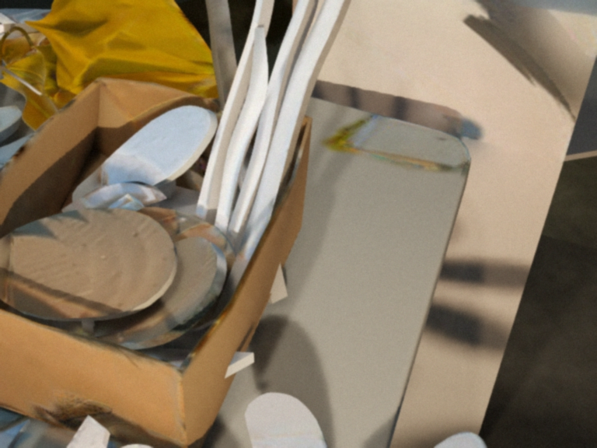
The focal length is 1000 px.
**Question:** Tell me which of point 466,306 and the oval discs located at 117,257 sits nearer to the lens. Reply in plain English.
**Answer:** The oval discs located at 117,257 is in front.

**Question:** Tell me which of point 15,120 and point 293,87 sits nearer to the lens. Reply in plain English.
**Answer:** Point 293,87 is in front.

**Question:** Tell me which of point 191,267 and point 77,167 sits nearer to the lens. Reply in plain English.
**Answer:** Point 191,267 is in front.

